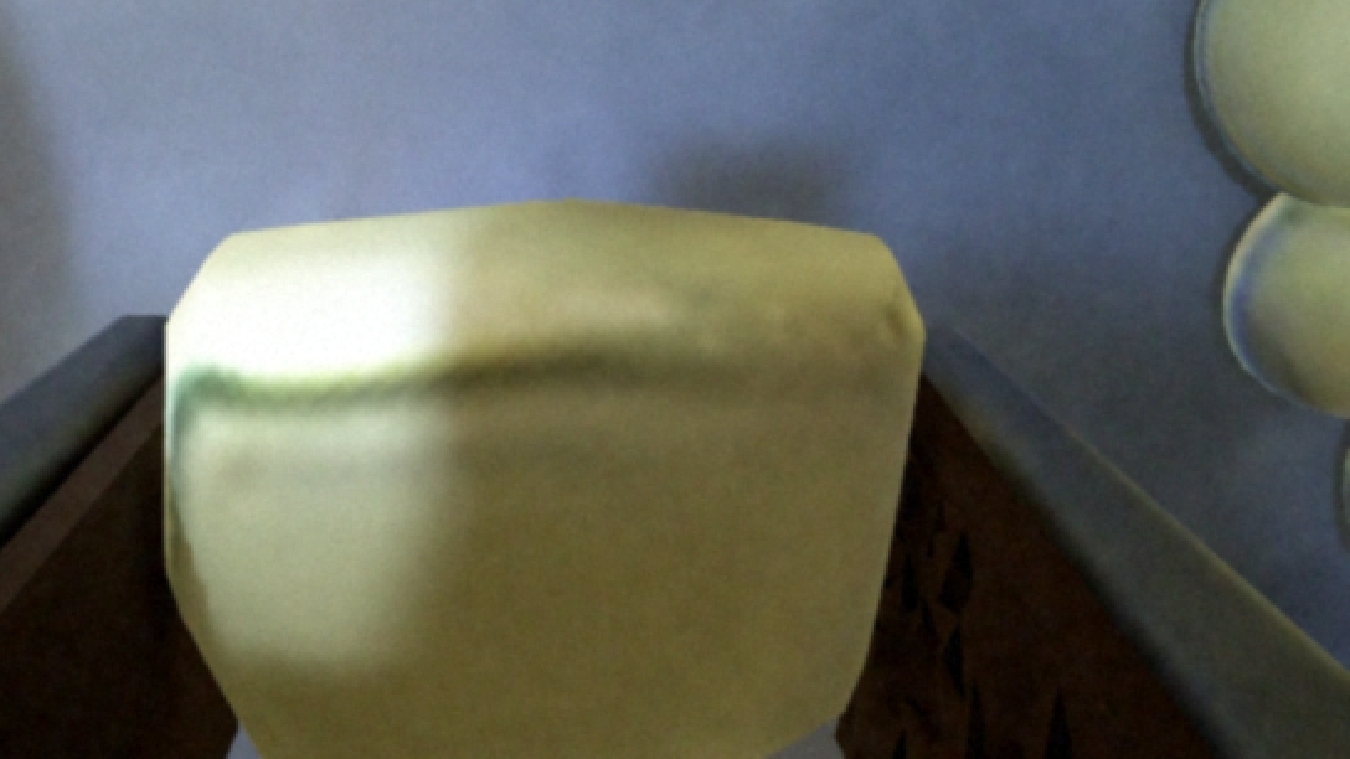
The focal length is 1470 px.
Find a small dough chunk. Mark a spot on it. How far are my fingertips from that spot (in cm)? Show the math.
Where the fingertips would meet: at (536, 541), depth ~ 8.7 cm
Small dough chunk: at (361, 412), depth ~ 6.3 cm
Forward = object depth - fingertip depth = 6.3 - 8.7 = -2.4 cm
Right of the fingertips ~ -0.7 cm
Down from the fingertips ~ -1.0 cm
Total distance = sqrt(forward**2 + right**2 + down**2) = sqrt((-2.4)**2 + (-0.7)**2 + (-1.0)**2) = 2.7 cm
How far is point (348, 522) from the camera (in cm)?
6.5
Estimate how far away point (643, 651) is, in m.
0.067
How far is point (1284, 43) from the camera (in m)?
0.202
